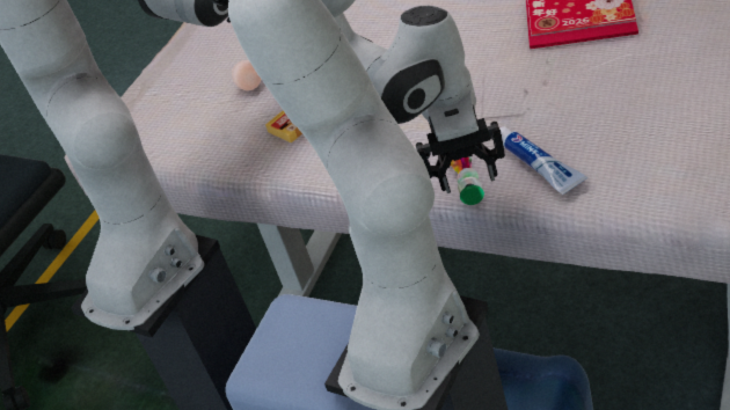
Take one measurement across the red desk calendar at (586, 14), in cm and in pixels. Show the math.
True span ≈ 21.0 cm
Opposite edges: (527, 23), (633, 8)
Span in the image = sqrt((633 - 527)^2 + (23 - 8)^2) = 107 px
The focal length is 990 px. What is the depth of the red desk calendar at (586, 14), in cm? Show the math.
Depth = focal length * true span / span in the image = 990 * 21.0 / 107 = 194.3 cm
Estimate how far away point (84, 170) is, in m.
1.49
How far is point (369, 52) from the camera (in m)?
1.45
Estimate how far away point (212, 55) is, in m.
2.21
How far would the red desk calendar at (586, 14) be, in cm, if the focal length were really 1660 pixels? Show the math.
Depth = focal length * true span / span in the image = 1660 * 21.0 / 107 = 325.8 cm
